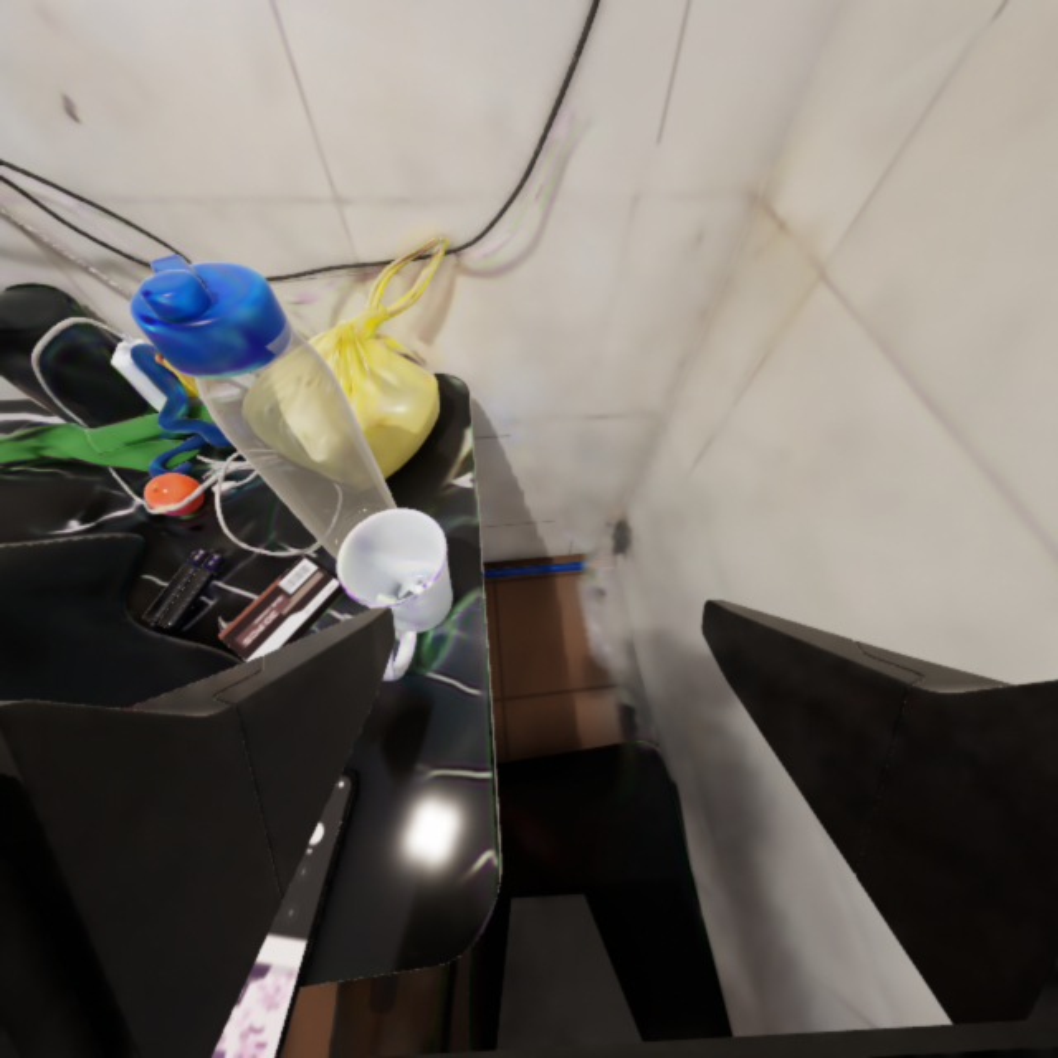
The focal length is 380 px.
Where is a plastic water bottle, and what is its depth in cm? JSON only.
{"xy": [313, 420], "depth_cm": 23.6}
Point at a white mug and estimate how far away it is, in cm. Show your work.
Pixel: (404, 556)
Edges: (372, 515), (424, 631)
Apparent span = √((424 - 372)² + (631 - 515)²) = 127 px
Physical span ≈ 11.3 cm
Distance from the camera = focal length · physical span / apparent span = 380 · 11.3 / 127 = 33.8 cm
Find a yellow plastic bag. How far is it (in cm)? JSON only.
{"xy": [356, 352], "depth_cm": 39.2}
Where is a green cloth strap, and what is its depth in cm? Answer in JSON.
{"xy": [133, 435], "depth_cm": 44.3}
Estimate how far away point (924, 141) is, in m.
0.253
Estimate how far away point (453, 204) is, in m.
0.381
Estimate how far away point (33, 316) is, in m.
0.389
